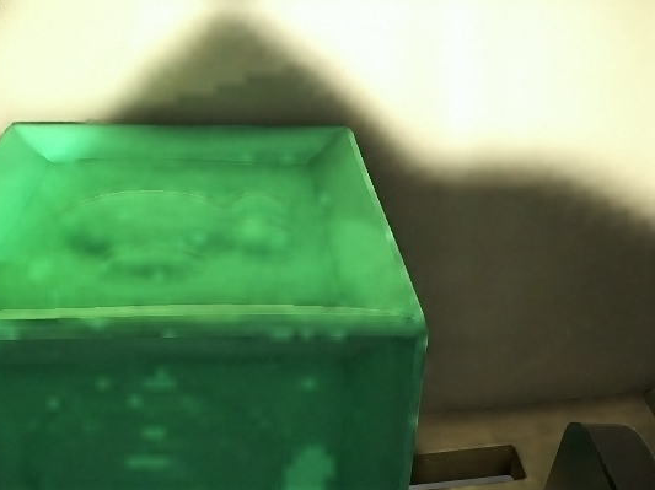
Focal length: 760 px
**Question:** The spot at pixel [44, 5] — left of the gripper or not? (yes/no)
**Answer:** Yes.

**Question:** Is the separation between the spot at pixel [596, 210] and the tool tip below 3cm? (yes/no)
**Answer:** No.

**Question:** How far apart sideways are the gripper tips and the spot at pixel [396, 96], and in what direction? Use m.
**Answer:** Right: 0.025m.

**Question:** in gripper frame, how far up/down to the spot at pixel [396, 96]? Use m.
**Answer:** Up: 0.030m.

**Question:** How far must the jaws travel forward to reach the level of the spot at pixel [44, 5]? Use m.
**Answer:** 0.035m.

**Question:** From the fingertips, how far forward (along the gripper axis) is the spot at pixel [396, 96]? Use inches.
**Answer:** 1.4in.

